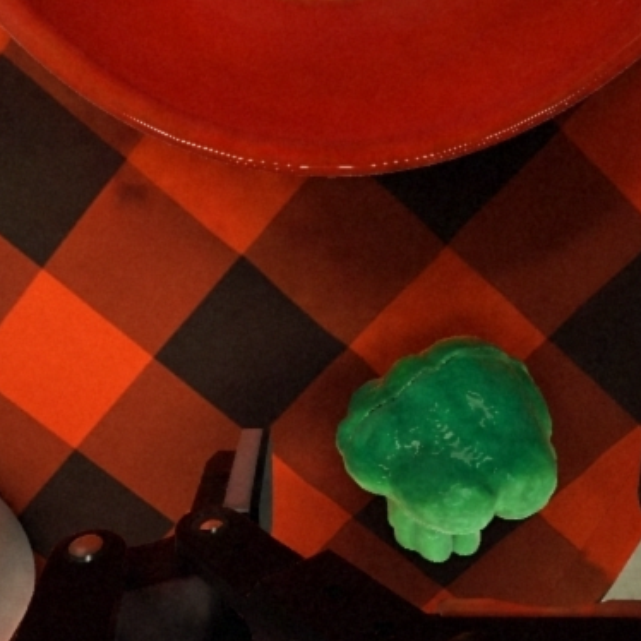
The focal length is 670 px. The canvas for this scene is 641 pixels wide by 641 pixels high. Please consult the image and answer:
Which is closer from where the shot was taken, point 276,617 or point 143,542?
point 276,617

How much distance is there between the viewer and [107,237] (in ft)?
0.61

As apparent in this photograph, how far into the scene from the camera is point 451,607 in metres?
0.09

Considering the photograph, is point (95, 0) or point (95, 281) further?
point (95, 281)

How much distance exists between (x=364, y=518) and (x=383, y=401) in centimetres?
6.6

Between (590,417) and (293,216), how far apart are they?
10.6 centimetres

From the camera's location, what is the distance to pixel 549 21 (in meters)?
0.14

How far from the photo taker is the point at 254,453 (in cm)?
13.4

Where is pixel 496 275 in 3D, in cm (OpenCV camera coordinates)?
(4.8, -1.2, 19.0)

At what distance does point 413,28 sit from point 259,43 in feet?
0.12

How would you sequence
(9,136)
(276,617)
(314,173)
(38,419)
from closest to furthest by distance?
(276,617), (314,173), (9,136), (38,419)

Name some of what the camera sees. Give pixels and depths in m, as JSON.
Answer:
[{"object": "green broccoli", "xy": [460, 398], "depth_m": 0.155}]

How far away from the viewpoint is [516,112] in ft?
0.41

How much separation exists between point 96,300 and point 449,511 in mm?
114

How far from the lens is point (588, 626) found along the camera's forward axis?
0.281ft

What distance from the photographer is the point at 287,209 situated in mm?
184

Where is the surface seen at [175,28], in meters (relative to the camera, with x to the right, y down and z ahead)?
(-0.034, -0.067, 0.156)

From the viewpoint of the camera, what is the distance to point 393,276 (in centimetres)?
19.0
